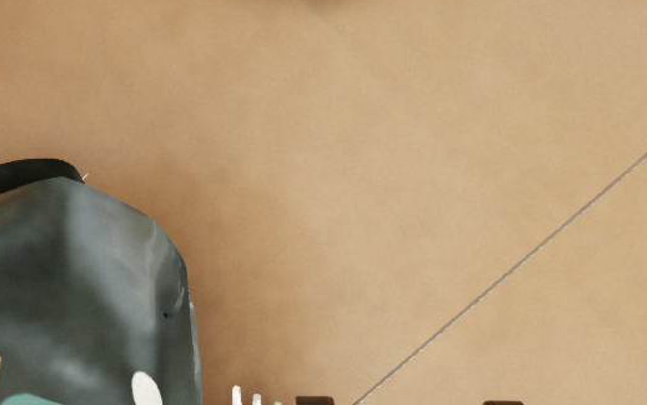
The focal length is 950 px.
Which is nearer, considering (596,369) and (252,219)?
(596,369)

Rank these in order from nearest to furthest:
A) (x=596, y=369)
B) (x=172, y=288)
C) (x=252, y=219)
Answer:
(x=172, y=288)
(x=596, y=369)
(x=252, y=219)

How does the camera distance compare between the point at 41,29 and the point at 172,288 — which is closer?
the point at 172,288

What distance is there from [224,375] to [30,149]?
0.280ft

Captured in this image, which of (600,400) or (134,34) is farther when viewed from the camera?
(134,34)

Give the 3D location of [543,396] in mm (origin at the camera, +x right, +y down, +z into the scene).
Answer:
(54, 48, 236)

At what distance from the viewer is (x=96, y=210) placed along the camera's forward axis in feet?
0.648

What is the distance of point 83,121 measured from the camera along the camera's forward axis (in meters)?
0.264

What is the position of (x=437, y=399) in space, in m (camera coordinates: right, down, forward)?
(0.029, 0.050, 0.242)

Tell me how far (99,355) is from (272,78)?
89 millimetres

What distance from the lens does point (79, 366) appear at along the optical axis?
0.199 metres

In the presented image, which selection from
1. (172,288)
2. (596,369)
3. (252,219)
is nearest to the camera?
(172,288)

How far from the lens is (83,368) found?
0.653ft

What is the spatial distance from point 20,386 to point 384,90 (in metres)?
0.113

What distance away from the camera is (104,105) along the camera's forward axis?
262 mm

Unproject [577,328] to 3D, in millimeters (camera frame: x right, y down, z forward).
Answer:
(62, 31, 233)

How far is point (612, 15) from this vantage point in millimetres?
227

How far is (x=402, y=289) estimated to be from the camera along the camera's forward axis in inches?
9.58

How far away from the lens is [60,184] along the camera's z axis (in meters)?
0.192

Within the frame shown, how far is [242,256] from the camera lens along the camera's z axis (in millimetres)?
254

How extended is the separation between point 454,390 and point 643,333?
4.8 centimetres

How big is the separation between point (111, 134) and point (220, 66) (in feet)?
0.121

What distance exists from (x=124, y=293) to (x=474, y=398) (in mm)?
94
